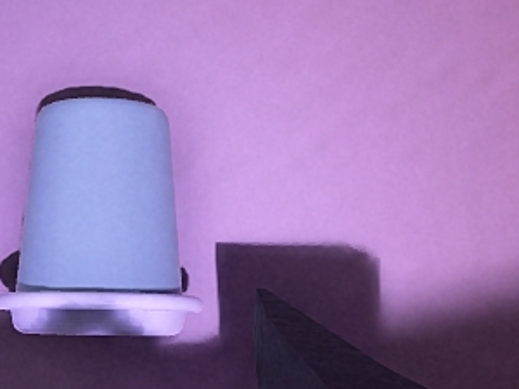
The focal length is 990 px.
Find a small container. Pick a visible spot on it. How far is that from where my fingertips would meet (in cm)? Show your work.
Where the fingertips would meet: at (95, 303), depth ≈ 17.0 cm
Small container: at (106, 197), depth ≈ 17.1 cm
Forward = object depth − fingertip depth = 17.1 − 17.0 = 0.1 cm
Right of the fingertips ≈ 0.2 cm
Down from the fingertips ≈ -1.8 cm
Total distance = √(forward² + right² + down²) = √(0.1² + 0.2² + (-1.8)²) = 1.8 cm
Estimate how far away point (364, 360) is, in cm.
13.4
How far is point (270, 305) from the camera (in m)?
0.16
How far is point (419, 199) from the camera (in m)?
0.20
